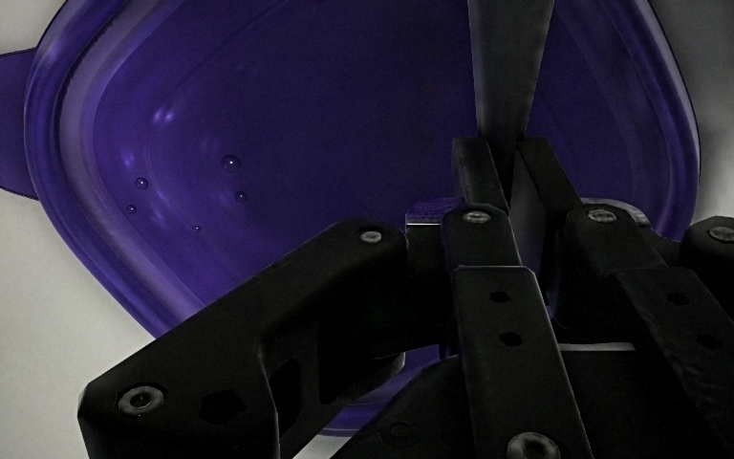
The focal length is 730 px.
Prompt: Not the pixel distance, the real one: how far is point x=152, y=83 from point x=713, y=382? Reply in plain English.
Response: They're about 15.9 cm apart.

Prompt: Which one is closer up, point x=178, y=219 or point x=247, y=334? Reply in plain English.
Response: It looks like point x=247, y=334 is nearer.

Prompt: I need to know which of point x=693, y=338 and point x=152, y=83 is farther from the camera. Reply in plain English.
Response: Point x=152, y=83.

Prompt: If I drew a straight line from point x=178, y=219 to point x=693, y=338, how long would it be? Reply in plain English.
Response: Somewhere around 16.0 cm.

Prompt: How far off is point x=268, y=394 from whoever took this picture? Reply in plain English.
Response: I'd estimate 8.7 cm.

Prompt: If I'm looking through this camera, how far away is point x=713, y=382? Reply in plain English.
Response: Its depth is about 8.1 cm.

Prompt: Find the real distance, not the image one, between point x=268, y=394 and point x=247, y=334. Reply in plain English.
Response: Straight line: 1.2 cm.

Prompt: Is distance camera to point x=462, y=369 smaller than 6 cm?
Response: nope

